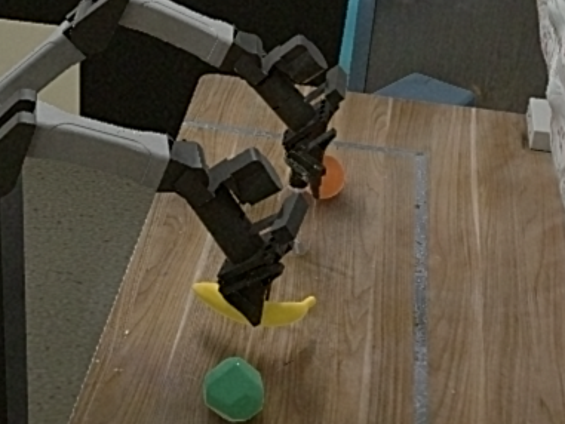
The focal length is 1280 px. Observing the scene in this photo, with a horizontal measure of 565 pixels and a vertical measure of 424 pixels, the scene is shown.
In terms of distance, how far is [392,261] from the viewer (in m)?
2.085

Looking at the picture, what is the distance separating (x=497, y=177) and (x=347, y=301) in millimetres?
505

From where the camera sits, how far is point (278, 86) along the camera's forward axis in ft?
6.915

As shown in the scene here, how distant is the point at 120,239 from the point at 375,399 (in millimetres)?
1908

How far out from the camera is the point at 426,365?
187.0 centimetres

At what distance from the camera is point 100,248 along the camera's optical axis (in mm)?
3559

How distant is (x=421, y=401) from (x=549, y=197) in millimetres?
638

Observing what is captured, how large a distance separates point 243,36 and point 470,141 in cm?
57.1

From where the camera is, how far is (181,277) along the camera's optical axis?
1999 millimetres

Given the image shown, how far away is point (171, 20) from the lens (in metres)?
2.042

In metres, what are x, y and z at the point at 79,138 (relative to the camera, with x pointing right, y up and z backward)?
(-0.261, 0.094, -1.637)

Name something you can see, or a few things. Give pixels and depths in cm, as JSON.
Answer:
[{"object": "green faceted block", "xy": [236, 390], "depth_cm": 168.6}, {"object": "yellow toy banana", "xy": [269, 318], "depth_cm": 181.1}]

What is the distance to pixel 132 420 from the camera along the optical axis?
1721 mm

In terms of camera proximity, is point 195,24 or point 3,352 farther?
point 3,352

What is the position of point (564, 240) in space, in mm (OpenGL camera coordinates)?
(480, -49, -2181)

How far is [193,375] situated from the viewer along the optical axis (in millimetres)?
1807

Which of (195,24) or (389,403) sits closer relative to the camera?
(389,403)

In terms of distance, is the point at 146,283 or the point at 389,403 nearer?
the point at 389,403
